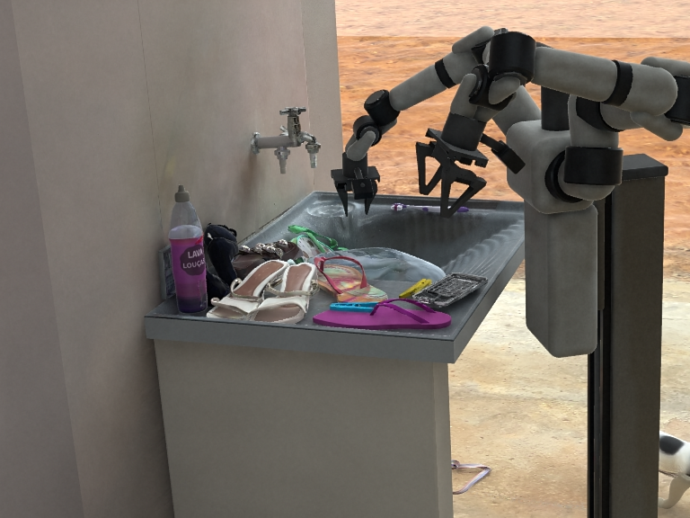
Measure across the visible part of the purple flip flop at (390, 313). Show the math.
Real size: about 22.9 cm
Edge pixels: (316, 315), (444, 313)
Apparent size = sqrt((444 - 316)^2 + (315 - 313)^2) = 128 px
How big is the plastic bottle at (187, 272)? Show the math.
Real size: about 20.4 cm
Edge pixels: (184, 202), (190, 313)
Apparent size = sqrt((190 - 184)^2 + (313 - 202)^2) = 111 px
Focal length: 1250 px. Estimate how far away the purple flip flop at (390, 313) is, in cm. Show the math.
Distance from the camera = focal length * real size / apparent size = 1250 * 22.9 / 128 = 223.6 cm
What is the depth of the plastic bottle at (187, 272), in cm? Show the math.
Distance from the camera = focal length * real size / apparent size = 1250 * 20.4 / 111 = 229.7 cm
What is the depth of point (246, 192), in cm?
263.5
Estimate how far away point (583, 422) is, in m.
4.12
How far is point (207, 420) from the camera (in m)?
2.30
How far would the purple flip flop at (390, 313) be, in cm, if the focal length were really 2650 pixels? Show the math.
Distance from the camera = focal length * real size / apparent size = 2650 * 22.9 / 128 = 474.1 cm
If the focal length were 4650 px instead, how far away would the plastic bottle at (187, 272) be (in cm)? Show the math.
Distance from the camera = focal length * real size / apparent size = 4650 * 20.4 / 111 = 854.6 cm
